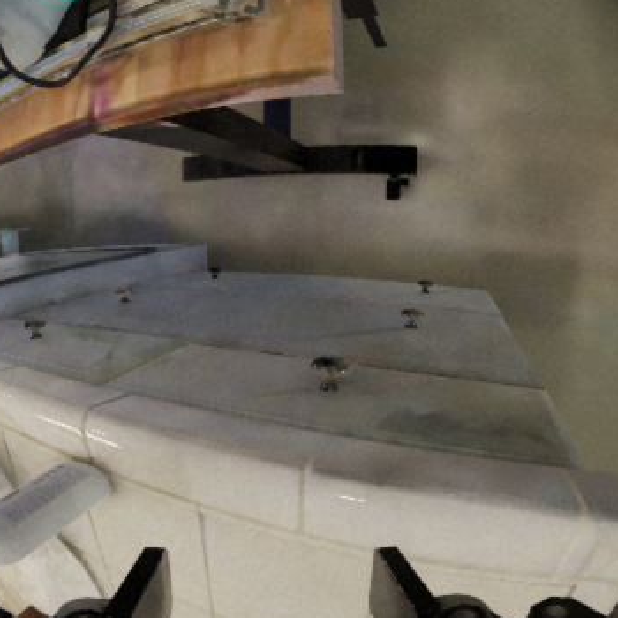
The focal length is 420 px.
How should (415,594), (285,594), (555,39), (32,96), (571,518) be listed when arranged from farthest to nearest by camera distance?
(555,39) → (32,96) → (285,594) → (571,518) → (415,594)

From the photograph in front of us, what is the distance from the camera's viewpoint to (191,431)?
226 millimetres

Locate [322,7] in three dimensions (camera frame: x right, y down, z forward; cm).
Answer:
(1.7, -22.2, 25.3)

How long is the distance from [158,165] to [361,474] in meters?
1.27

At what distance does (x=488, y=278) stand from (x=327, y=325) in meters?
0.65

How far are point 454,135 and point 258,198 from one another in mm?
558

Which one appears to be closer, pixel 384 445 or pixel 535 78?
pixel 384 445

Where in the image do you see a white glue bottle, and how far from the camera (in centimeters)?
[59,507], 20.0 centimeters

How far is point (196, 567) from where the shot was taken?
23.5cm

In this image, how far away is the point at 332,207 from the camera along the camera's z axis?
1.08 meters

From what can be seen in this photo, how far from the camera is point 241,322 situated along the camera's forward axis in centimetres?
52.5

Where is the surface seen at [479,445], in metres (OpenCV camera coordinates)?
(0.108, 0.082, 0.236)

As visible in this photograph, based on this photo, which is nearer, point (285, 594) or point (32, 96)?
point (285, 594)

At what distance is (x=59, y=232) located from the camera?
141.9 cm

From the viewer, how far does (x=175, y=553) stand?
0.783ft

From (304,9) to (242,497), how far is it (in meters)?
0.33

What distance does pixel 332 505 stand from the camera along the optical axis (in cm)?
18.8

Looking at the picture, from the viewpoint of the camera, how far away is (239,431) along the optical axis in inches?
9.15
